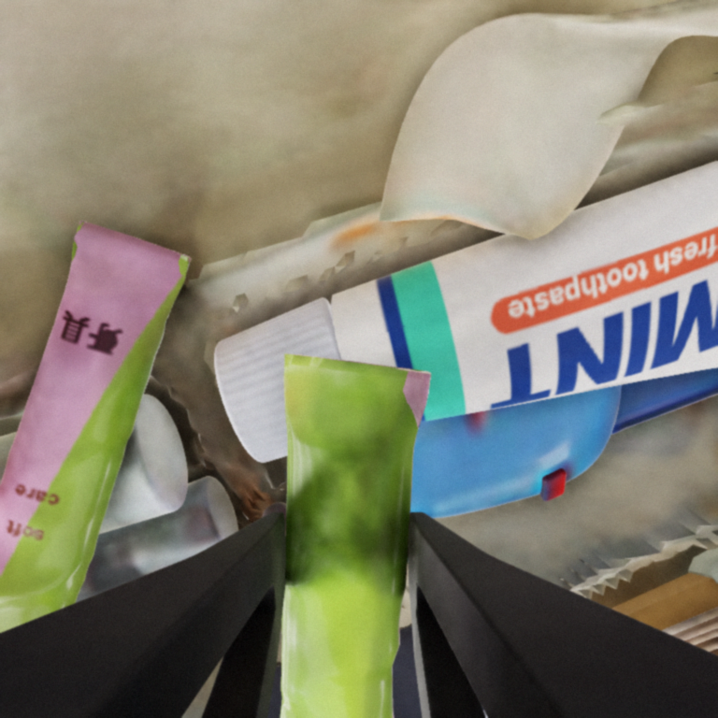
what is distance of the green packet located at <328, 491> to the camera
I'd say 10.2 cm.

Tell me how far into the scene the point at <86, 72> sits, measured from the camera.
Somewhere near 11.3 cm.

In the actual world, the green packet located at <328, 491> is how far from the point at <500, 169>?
They're about 7.9 cm apart.

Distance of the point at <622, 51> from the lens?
It's 11.7 cm away.

